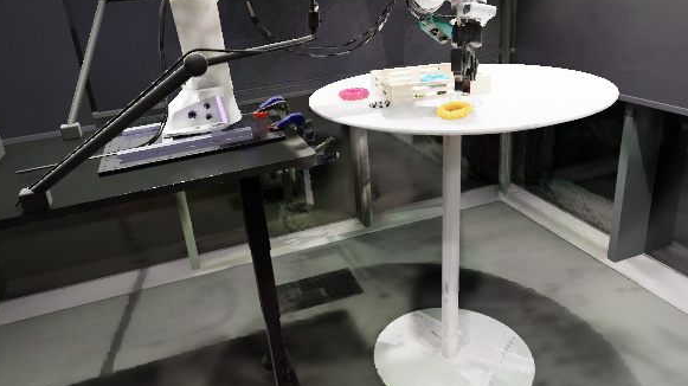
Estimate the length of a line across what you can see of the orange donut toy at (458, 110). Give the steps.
True size ≈ 8.5 cm
Opposite edges: (436, 110), (472, 110)
Size in the image = 472 - 436 = 36 px
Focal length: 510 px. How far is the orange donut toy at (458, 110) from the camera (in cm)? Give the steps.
Distance = focal length × true size / size in the image = 510 × 8.5 / 36 = 120.4 cm
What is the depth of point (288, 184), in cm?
140.1
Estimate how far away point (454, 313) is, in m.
1.872
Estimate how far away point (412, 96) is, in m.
1.477
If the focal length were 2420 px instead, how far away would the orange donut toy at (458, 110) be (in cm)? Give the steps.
Distance = focal length × true size / size in the image = 2420 × 8.5 / 36 = 571.4 cm
